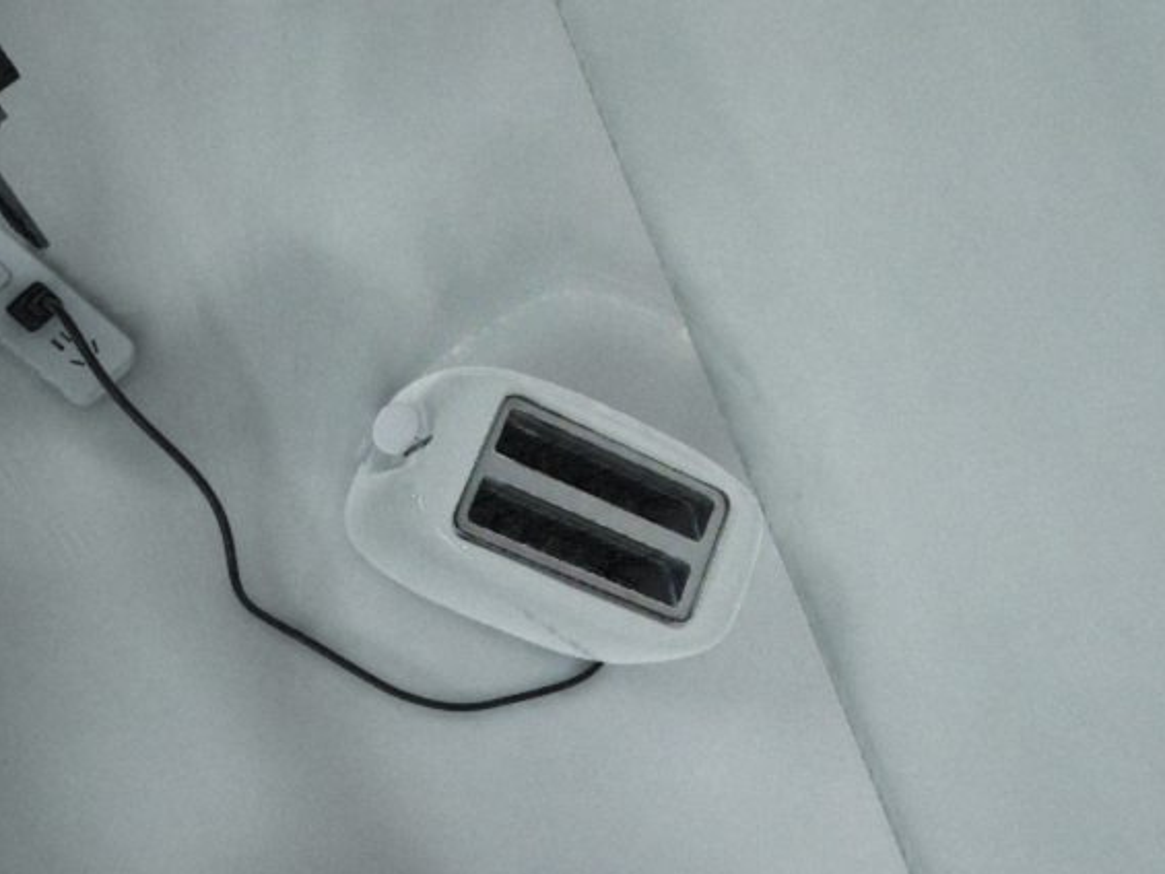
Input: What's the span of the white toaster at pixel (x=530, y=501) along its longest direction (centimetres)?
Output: Roughly 25.5 cm.
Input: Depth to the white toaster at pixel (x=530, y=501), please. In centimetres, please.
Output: It's about 71.0 cm away.
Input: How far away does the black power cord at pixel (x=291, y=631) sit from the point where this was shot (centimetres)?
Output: Estimated at 76.8 cm.
